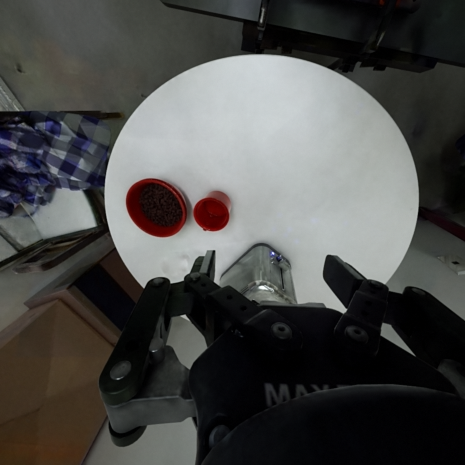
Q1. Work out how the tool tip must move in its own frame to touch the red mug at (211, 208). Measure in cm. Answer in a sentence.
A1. It's 9.6 cm to the left, 4.8 cm down and 41.3 cm forward.

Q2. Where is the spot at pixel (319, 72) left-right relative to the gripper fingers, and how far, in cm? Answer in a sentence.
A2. In the left-right direction, the spot at pixel (319, 72) is displaced from the claw by 14.3 cm to the right.

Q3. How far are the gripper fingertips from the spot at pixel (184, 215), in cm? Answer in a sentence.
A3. The gap from the gripper tips to the spot at pixel (184, 215) is around 39.1 cm.

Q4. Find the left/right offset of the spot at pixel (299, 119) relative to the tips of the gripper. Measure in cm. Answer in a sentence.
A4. The horizontal offset in the image from the tool tip to the spot at pixel (299, 119) is 11.8 cm to the right.

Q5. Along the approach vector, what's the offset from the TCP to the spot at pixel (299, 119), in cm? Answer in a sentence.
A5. The remaining forward travel before the fingers are even with the spot at pixel (299, 119) is 35.3 cm.

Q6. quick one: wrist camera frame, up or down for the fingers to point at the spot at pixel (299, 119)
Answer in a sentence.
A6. From the wrist cam's viewpoint, getting the tool on the spot at pixel (299, 119) means going up.

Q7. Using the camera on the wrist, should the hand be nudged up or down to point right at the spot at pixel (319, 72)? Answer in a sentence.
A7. Per the wrist feed, pointing the jaws at the spot at pixel (319, 72) needs a move up.

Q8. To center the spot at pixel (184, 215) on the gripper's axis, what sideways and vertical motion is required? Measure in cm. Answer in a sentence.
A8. The gripper should go 16.0 cm to the left and 5.5 cm down.

